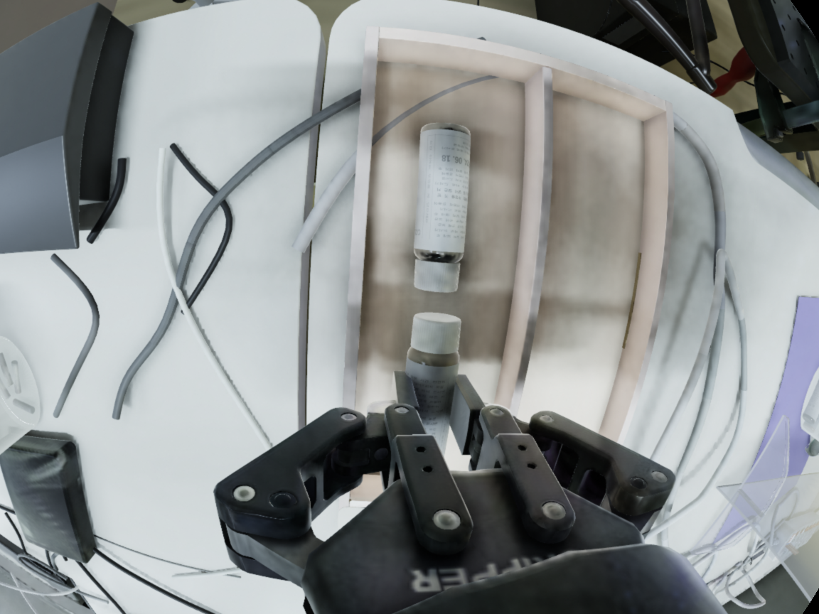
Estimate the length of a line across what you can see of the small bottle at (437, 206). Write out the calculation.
Actual size ≈ 2.3 cm
Edges: (416, 205), (467, 208)
Apparent size = √((467 − 416)² + (208 − 205)²) = 51 px
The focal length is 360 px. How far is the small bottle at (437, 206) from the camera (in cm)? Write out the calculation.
Depth = focal length × actual size / apparent size = 360 × 2.3 / 51 = 16.2 cm
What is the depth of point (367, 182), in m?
0.150
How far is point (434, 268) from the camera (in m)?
0.160
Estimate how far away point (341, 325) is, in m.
0.198
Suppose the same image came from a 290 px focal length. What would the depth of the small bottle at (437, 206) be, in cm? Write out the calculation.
Depth = focal length × actual size / apparent size = 290 × 2.3 / 51 = 13.1 cm
